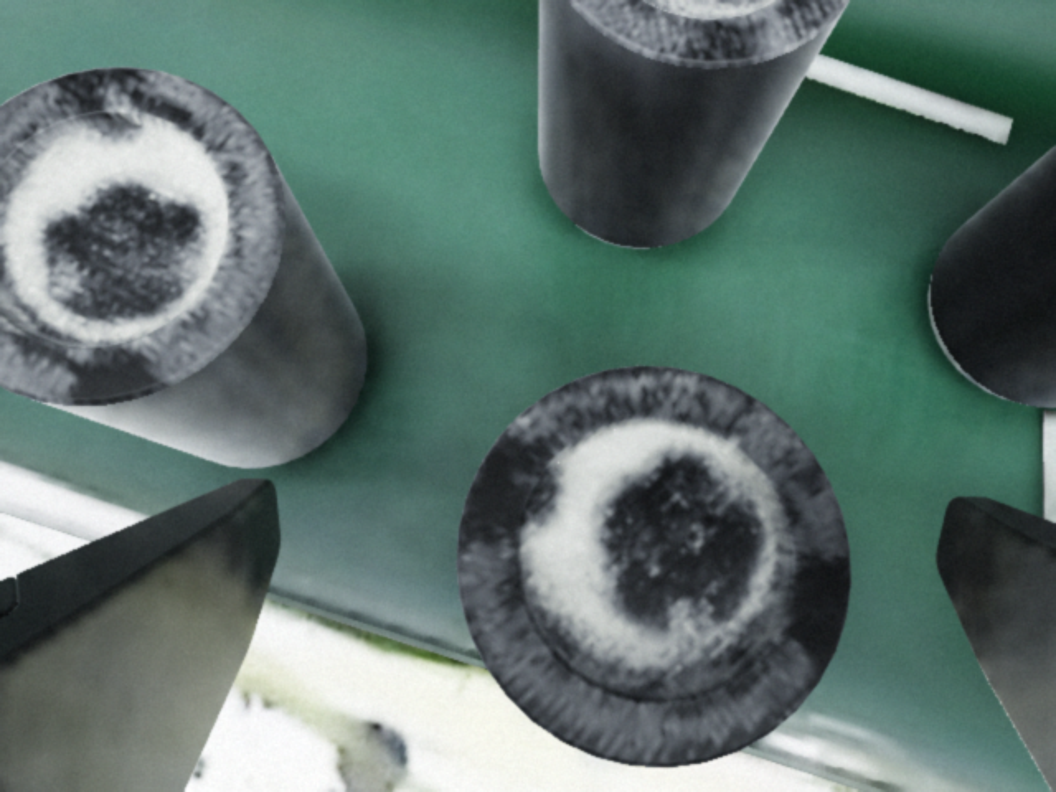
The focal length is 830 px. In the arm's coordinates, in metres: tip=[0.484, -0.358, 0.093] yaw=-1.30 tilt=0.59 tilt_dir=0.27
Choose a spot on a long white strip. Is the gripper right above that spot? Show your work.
Long white strip: pixel (985, 126)
Going straight down, the gripper lands at: (593, 536)
Gap right in the picture ≈ 0.124 m
Gap up in the picture ≈ 0.130 m
Picture right, in the arm's axes = (cos(yaw), sin(yaw)) = (cos(-1.30), sin(-1.30)) = (0.267, -0.964)
Picture up, in the arm's axes = (-sin(yaw), cos(yaw)) = (0.964, 0.267)
Move = gap right × picture right + gap up × picture up = 0.124 × (0.267, -0.964) + 0.130 × (0.964, 0.267) = (0.158, -0.085) m
Goal = tip + move = (0.484, -0.358) + (0.158, -0.085) = (0.642, -0.443) m
Distance to move = √(0.158² + (-0.085)²) = 0.179 m
Lined up (within 0.02 m)? 0.179 ≥ 0.02, so no
